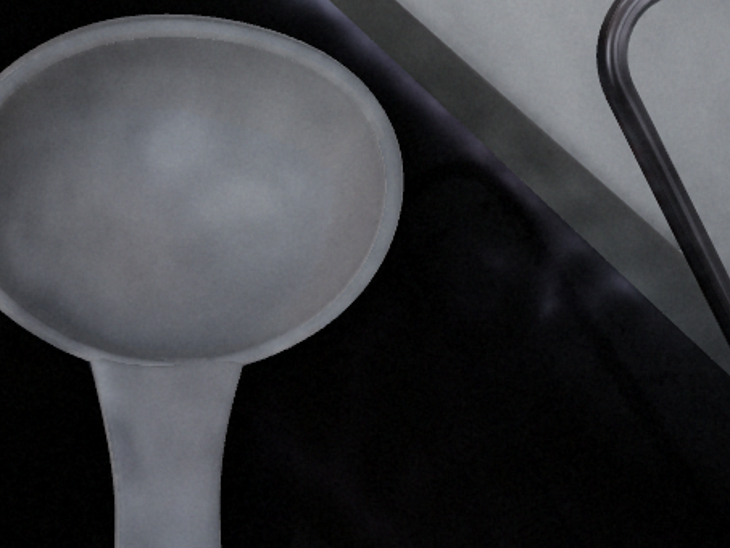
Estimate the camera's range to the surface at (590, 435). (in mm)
182 millimetres

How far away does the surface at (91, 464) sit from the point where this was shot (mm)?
174 millimetres

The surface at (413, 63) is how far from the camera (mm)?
183 millimetres

